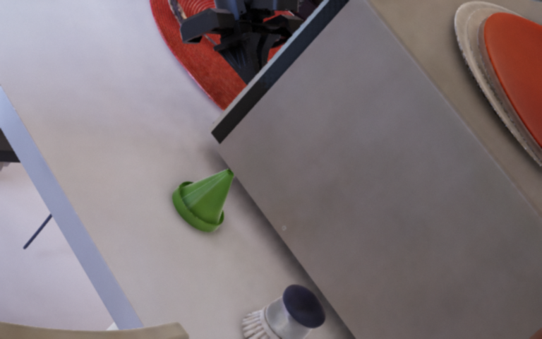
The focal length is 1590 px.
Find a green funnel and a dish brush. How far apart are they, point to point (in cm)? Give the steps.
Green funnel: pixel (190, 203), depth ≈ 184.2 cm
Dish brush: pixel (305, 316), depth ≈ 173.4 cm
Difference across the image ≈ 17.8 cm
Depth difference = 184.2 − 173.4 = 10.8 cm
Distance = √(difference across the image² + depth difference²) = √(17.8² + 10.8²) = 20.8 cm
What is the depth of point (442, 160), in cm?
177.5
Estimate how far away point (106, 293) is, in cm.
169.4
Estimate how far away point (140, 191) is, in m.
1.827
